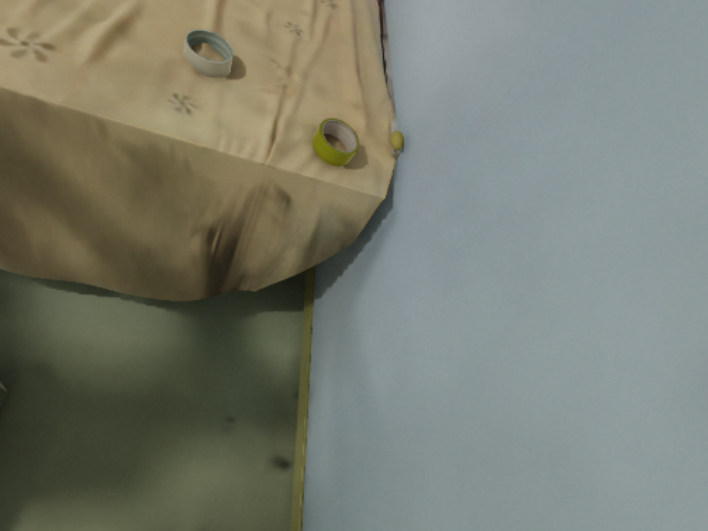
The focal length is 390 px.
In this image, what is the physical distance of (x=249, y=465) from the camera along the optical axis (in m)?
1.239

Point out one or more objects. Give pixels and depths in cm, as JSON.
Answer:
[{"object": "white tape roll", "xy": [221, 71], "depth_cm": 82.8}, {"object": "yellow tape roll", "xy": [348, 140], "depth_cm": 88.6}]

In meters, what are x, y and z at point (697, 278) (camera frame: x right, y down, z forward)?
(0.302, 0.011, 0.305)

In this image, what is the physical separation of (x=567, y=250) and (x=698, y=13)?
260 millimetres

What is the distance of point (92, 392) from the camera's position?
1188 mm

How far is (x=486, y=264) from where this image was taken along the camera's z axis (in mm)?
577

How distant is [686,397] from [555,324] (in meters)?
0.153

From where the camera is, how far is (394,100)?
1050mm

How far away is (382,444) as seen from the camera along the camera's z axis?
778 millimetres

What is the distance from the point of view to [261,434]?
1.287 metres

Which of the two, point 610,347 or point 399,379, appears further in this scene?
point 399,379

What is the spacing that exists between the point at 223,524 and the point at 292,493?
0.197 meters

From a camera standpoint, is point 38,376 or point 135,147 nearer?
point 135,147

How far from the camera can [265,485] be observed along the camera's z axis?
1231mm

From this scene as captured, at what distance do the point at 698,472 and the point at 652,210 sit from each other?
0.234 m

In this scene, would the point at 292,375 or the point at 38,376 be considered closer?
the point at 38,376

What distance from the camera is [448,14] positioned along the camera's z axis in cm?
84.7

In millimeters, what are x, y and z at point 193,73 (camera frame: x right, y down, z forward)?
(-294, -363, 809)
